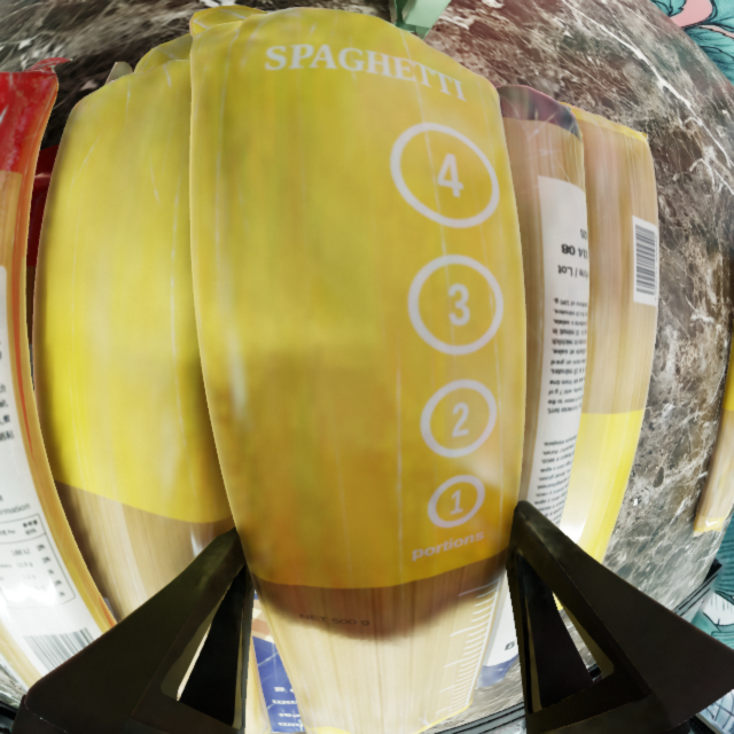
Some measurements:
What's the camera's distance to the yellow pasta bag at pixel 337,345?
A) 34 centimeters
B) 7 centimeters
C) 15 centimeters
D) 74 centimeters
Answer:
B
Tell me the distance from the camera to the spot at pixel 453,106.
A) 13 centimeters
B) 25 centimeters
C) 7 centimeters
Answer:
C
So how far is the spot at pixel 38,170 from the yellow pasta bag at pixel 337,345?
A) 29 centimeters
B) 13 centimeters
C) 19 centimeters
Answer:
B
